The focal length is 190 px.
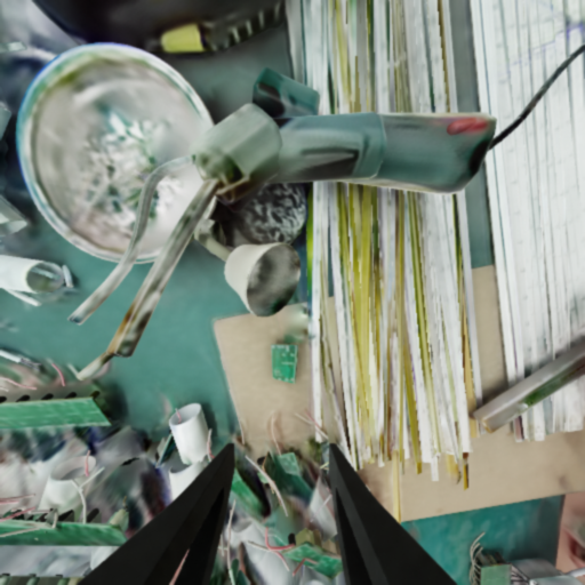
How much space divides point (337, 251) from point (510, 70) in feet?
0.630

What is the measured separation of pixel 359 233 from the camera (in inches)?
6.62

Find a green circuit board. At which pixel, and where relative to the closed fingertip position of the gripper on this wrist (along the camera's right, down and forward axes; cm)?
(289, 368), offset (0.3, -1.1, 7.8)

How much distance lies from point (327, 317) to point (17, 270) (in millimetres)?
244

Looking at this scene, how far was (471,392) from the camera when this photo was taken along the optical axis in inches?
7.32

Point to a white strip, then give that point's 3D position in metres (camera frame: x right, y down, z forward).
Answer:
(494, 191), at (0.169, -0.085, 0.161)

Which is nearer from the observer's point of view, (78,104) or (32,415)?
(78,104)

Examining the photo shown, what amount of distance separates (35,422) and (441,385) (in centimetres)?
36.7

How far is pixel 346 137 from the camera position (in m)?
0.102

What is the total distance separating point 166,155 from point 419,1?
0.707ft

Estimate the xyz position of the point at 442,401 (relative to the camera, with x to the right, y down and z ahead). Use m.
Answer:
(0.131, 0.095, 0.168)

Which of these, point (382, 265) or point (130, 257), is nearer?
point (130, 257)

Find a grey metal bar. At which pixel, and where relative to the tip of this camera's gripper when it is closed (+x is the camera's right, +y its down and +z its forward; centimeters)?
(527,399), offset (21.1, 1.5, 7.6)

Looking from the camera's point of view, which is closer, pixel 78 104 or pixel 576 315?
pixel 78 104

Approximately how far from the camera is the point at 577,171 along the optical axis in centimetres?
15.9

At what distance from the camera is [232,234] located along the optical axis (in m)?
0.162

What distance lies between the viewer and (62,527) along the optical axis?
140 millimetres

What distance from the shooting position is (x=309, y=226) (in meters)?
0.165

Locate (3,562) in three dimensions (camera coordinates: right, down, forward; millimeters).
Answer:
(-232, 218, 155)

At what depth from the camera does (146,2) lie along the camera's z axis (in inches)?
5.17
